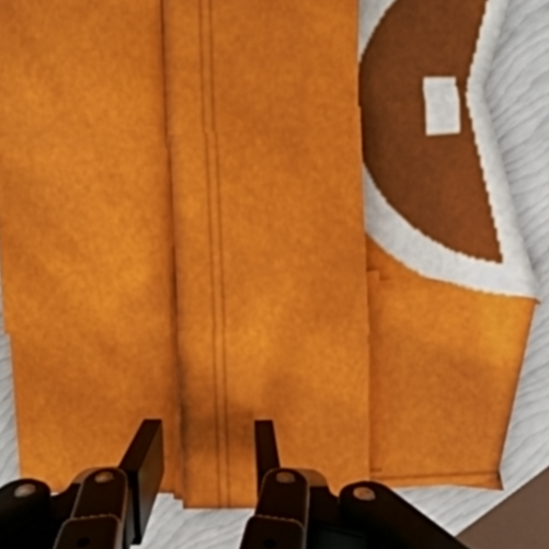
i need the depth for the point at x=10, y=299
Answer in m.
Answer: 0.155 metres.
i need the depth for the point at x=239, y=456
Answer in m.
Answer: 0.162 metres.
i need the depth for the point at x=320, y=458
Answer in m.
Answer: 0.165 metres.
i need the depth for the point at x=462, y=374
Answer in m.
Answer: 0.179 metres.
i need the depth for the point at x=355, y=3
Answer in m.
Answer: 0.160 metres.
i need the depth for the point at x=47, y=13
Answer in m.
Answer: 0.149 metres.
